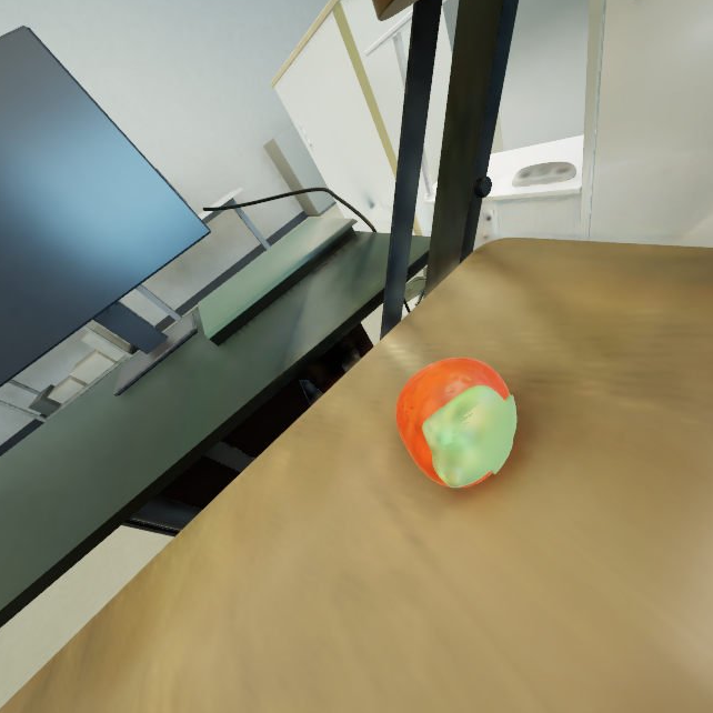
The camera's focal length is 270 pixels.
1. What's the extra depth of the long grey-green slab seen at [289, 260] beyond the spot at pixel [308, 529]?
469 mm.
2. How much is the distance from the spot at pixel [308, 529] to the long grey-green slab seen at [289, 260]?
548 mm.
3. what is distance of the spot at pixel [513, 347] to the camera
114 mm.
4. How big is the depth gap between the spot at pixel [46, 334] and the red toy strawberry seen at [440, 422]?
523 mm.
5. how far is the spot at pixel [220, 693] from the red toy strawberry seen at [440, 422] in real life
113 mm.
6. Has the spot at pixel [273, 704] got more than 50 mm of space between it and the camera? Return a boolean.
True
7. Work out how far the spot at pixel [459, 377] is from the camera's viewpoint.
74 mm.
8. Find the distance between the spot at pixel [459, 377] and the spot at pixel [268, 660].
108 mm.
